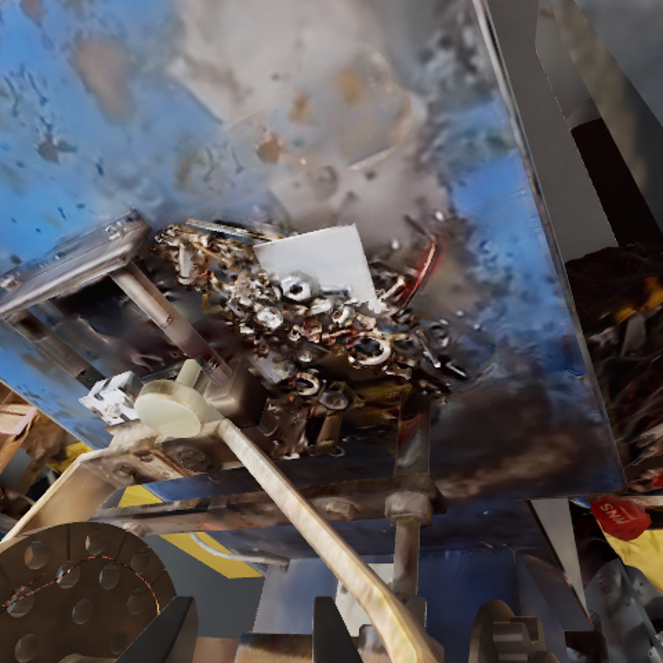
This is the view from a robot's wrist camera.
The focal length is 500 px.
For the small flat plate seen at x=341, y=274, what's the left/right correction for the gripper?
2.3 cm to the right
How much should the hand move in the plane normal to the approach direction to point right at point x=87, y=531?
9.3 cm to the left / 8.0 cm down
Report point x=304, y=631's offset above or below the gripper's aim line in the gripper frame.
33.0 cm down
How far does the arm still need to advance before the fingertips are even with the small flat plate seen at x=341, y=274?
13.6 cm
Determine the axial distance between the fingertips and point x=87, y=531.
9.5 cm
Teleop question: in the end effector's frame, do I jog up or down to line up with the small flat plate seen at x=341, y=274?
up
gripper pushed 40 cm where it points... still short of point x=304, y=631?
no
